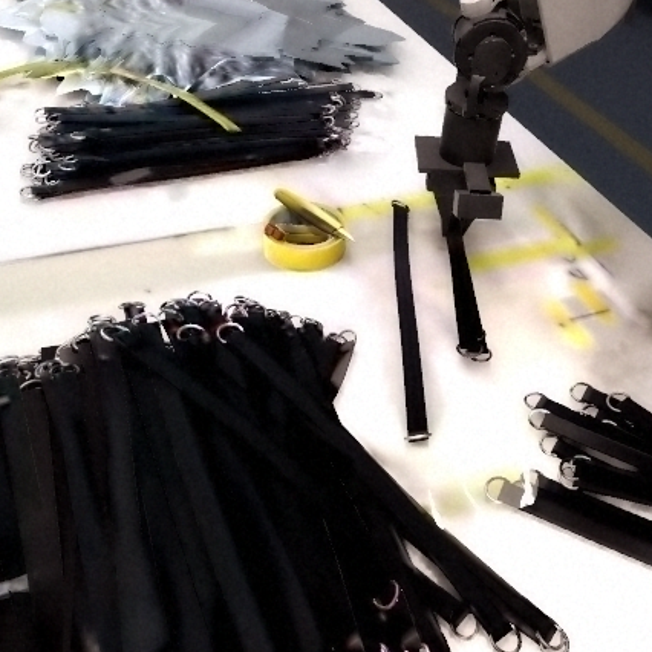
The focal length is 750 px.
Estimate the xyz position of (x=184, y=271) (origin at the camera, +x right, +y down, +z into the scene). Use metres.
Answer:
(-0.146, -0.057, 0.794)

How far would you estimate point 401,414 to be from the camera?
65.2 centimetres

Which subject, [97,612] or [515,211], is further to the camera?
[515,211]

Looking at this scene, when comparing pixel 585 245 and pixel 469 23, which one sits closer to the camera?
pixel 469 23

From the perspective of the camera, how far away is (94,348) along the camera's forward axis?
2.069ft

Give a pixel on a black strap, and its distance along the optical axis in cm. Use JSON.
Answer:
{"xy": [458, 248], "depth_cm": 78.7}

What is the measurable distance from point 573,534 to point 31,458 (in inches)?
16.01

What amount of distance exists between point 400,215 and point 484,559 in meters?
0.43

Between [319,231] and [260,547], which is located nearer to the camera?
[260,547]

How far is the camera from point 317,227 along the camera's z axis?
800 millimetres

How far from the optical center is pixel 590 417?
25.14 inches

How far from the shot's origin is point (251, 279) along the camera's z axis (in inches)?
30.95

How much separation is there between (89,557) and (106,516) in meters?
0.04

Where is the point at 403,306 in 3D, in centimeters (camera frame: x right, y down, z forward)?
(7.8, -2.0, 75.3)

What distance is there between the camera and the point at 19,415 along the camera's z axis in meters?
0.61

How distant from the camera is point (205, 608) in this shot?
0.47 meters

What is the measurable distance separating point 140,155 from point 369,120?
334mm

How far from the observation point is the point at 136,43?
3.791 ft
